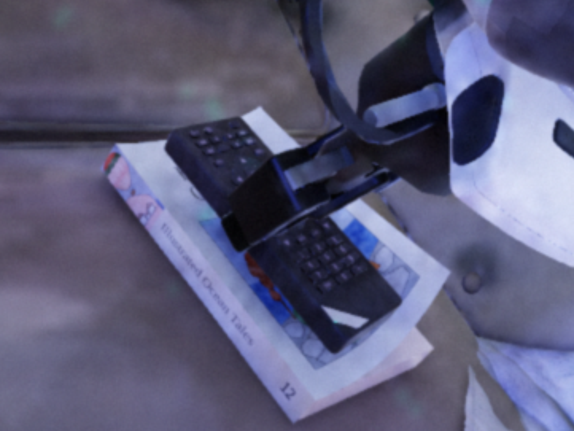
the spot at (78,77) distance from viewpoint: 49.6 centimeters
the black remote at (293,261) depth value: 38.5 centimeters
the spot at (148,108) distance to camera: 54.0 centimeters
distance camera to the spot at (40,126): 47.1 centimeters
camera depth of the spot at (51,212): 40.9 centimeters
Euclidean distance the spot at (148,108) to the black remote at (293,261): 21.6 centimeters
